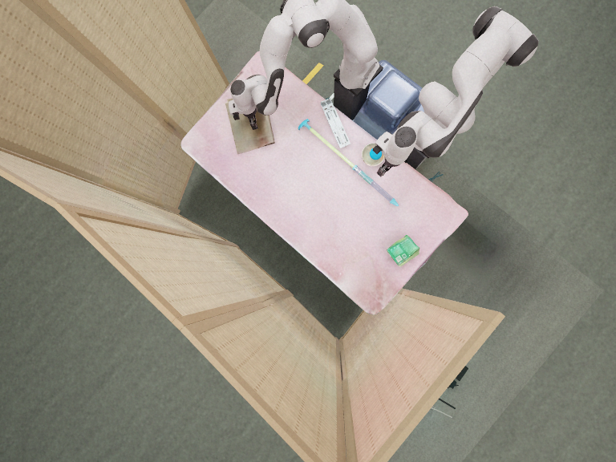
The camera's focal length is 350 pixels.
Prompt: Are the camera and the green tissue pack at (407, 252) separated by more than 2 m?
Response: No

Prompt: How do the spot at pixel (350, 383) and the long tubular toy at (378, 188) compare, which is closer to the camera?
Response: The spot at pixel (350, 383)

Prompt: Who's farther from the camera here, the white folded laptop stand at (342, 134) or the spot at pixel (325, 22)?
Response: The white folded laptop stand at (342, 134)

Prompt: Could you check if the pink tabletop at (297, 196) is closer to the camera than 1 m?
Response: No

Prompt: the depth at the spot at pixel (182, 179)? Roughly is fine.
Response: 2.5 m

